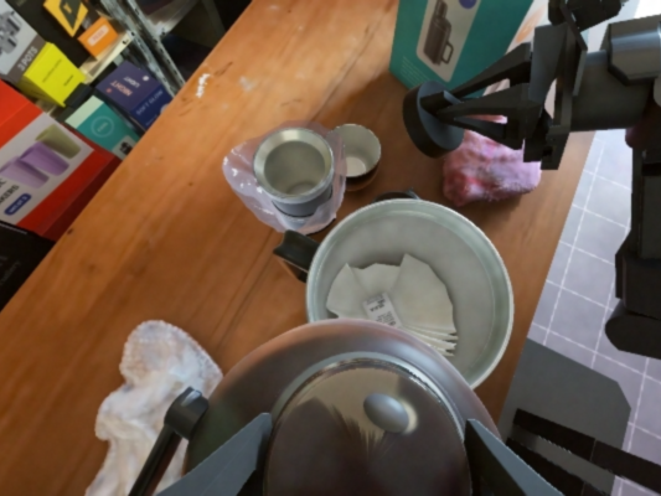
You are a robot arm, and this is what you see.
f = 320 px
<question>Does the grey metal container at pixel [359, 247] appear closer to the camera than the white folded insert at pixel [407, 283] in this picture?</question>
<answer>Yes</answer>
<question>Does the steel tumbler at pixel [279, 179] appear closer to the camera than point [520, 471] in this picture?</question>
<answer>No</answer>
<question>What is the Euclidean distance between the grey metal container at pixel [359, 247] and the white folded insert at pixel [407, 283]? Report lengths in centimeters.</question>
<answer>I get 8.9cm.</answer>
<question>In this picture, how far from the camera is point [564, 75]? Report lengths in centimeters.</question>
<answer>Estimated at 21.9cm.</answer>
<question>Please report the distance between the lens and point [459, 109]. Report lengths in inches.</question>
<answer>10.7in from the camera.</answer>
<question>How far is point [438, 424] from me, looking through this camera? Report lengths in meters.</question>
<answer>About 0.087m from the camera.</answer>
